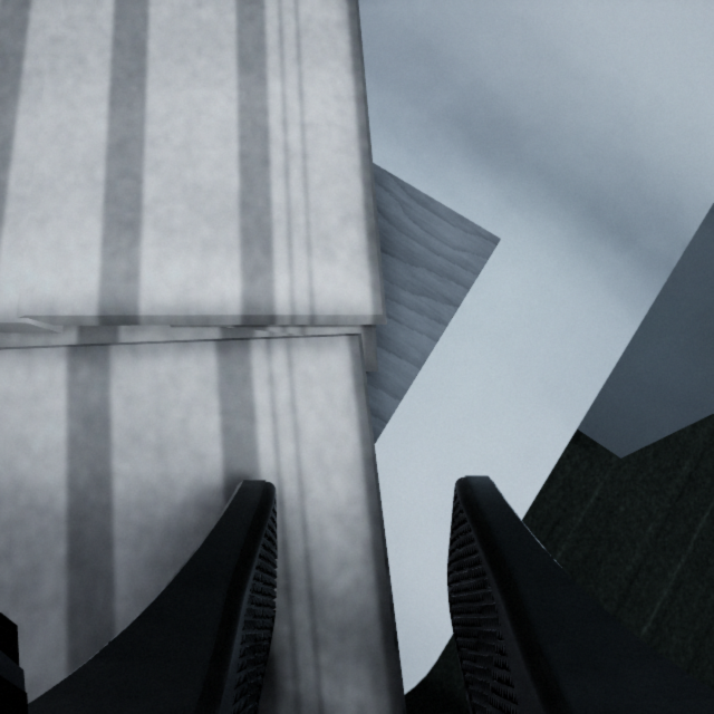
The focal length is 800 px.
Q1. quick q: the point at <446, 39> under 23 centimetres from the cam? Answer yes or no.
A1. No.

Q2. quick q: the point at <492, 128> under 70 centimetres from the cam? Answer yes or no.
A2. Yes.

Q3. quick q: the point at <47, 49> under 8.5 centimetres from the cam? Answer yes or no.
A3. No.

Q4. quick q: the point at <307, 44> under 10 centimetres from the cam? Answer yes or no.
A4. No.

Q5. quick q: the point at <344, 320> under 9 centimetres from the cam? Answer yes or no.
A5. No.

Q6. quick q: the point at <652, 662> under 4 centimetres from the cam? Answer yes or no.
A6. No.

